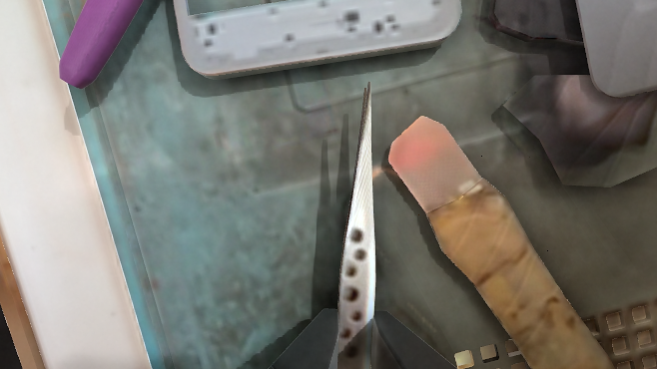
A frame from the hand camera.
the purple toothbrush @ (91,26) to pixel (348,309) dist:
0.095 metres
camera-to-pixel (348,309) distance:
0.098 metres
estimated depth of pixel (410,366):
0.070 metres
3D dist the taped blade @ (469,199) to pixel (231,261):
0.071 metres
